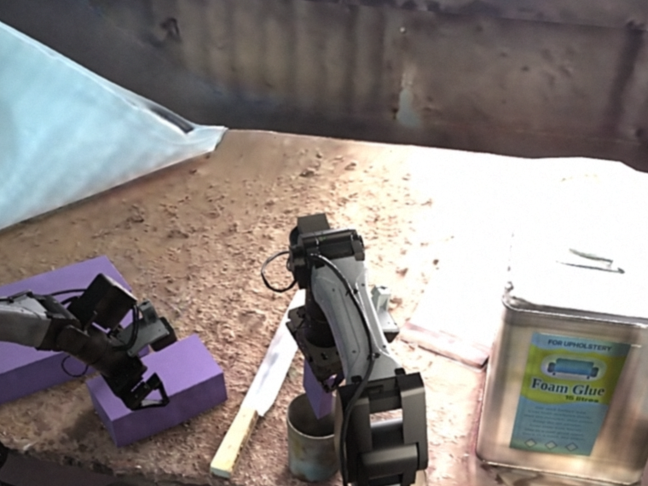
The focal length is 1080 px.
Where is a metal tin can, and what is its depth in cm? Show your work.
Location: (592, 271)
Edges: (573, 477), (615, 202)
Span in pixels = sqrt((615 - 573)^2 + (477 - 202)^2) = 278 px
Real span ≈ 39.9 cm
Depth = focal length * real span / span in pixels = 1080 * 39.9 / 278 = 155.0 cm
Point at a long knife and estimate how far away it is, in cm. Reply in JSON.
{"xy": [282, 356], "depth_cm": 181.8}
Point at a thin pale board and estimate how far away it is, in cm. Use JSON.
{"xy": [461, 308], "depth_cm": 185.9}
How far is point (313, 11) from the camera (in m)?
2.530
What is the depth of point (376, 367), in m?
1.161
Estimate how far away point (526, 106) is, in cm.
253.1
